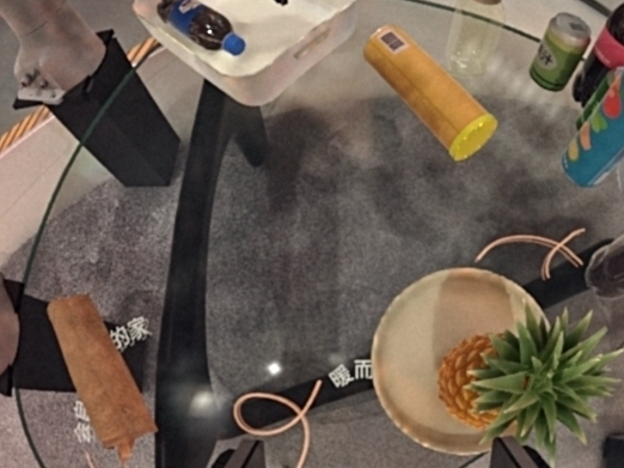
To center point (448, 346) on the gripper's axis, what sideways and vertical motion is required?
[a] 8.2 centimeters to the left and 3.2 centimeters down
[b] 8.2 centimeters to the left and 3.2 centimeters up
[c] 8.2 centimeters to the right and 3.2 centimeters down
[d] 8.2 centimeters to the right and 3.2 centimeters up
[c]
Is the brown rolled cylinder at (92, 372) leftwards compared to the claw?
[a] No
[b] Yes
[b]
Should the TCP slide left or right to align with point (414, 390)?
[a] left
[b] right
[b]
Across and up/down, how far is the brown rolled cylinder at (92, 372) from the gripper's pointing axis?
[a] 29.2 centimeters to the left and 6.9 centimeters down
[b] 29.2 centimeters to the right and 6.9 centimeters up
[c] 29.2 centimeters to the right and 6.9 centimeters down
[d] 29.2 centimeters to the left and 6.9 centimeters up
[a]
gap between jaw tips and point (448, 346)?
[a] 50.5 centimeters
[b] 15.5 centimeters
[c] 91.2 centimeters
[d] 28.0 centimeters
[d]
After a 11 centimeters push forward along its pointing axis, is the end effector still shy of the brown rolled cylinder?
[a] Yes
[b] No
[a]
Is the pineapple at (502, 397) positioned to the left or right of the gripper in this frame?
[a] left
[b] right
[b]
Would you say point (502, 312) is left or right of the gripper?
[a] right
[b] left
[a]
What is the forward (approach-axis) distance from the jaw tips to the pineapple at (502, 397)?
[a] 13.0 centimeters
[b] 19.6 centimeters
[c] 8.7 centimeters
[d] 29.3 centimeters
[c]
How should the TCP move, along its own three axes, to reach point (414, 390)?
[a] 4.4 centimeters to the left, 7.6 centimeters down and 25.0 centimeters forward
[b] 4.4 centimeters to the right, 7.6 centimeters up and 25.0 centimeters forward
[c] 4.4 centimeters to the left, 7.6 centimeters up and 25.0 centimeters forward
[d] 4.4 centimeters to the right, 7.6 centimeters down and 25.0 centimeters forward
[d]
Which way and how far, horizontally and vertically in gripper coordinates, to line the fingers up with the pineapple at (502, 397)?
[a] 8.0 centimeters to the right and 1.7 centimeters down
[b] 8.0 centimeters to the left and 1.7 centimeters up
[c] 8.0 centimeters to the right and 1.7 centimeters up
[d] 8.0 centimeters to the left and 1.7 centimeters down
[a]
